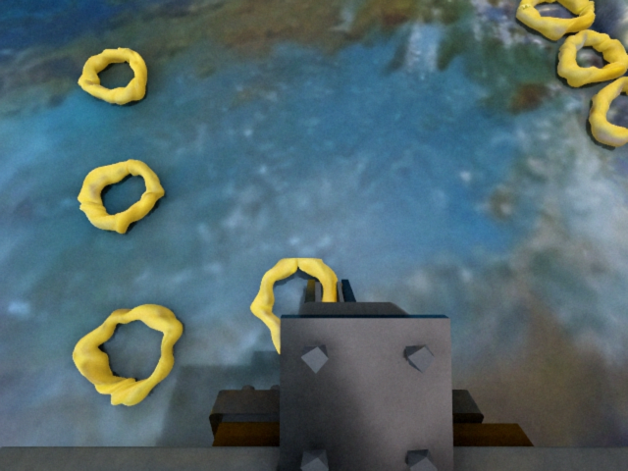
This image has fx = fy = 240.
- The point at (125, 389) — depth, in cm? Return JSON.
- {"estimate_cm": 14.1}
- From where this photo was taken, how far away is the point at (577, 174), in cm? Return JSON.
- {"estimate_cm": 18.4}
- Guess how far the dough ring seen at (331, 279) is from the lens. Answer in cm. Return JSON.
- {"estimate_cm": 13.7}
